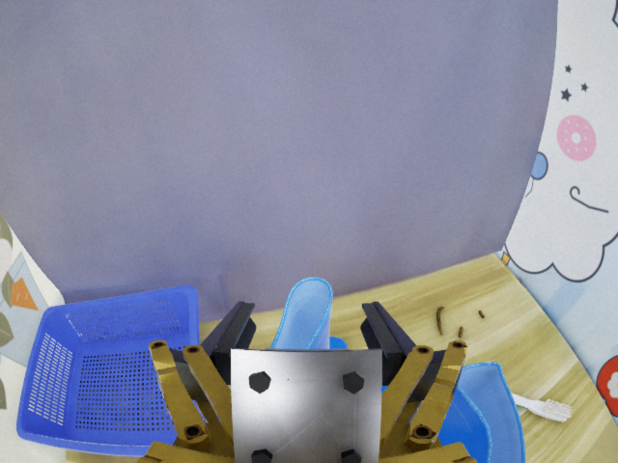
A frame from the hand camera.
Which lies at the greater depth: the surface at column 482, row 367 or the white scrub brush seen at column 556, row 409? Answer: The white scrub brush seen at column 556, row 409.
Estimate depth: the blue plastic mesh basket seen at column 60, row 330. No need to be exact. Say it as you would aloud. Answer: Thirty-four centimetres.
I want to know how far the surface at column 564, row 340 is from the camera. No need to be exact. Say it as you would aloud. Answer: Thirty-seven centimetres.
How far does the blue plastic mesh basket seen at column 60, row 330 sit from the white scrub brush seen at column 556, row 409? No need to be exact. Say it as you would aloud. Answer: Ninety-one centimetres.
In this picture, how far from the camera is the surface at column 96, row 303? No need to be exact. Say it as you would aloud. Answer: Thirty-six centimetres.
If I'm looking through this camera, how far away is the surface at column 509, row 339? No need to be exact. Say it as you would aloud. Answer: Forty centimetres.
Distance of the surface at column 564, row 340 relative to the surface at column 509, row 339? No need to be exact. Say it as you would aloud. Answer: Seventeen centimetres.
